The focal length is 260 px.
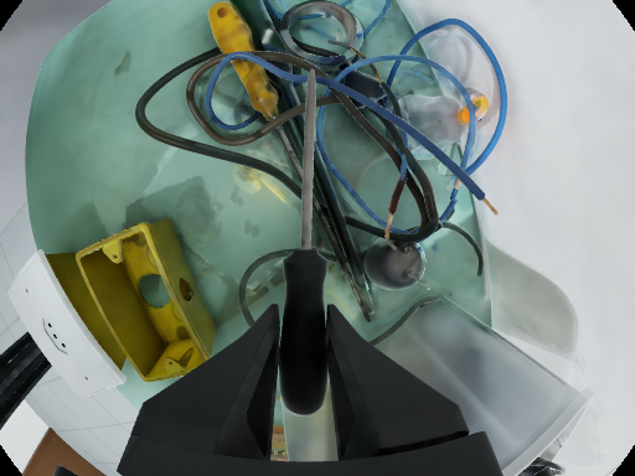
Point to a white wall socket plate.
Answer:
(87, 363)

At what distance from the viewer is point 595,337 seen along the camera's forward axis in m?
0.086

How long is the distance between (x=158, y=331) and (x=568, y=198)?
0.987 feet

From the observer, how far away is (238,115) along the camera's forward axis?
16.4 centimetres

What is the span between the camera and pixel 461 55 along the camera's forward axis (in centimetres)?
11.6

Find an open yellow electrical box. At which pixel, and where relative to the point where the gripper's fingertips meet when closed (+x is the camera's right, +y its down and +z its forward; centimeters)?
(184,343), offset (-10.3, 5.3, 6.9)

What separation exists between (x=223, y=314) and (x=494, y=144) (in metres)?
0.217

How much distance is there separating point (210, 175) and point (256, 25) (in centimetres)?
11.2

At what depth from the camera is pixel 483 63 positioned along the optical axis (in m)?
0.105

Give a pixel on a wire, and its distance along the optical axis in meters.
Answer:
(393, 201), 0.141 meters

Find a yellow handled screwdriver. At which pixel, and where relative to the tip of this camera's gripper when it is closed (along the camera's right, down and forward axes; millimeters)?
(239,39), offset (-44, -164, 17)

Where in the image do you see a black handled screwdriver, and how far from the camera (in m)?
(305,315), 0.099 m

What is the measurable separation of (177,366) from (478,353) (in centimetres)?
20.2

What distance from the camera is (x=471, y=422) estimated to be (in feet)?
0.319

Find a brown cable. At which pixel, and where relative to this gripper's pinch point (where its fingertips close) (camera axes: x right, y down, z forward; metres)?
(270, 124), offset (-0.023, -0.105, 0.038)

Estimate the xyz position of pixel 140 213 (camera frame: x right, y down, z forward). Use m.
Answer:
(-0.132, -0.018, 0.164)

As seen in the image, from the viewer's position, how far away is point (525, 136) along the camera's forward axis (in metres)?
0.106

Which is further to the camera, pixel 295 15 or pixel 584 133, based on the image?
pixel 295 15

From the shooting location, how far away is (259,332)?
0.258ft

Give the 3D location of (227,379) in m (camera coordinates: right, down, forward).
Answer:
(-0.021, 0.033, 0.051)

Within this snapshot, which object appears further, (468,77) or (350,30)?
(350,30)

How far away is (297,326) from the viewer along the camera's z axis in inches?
3.90
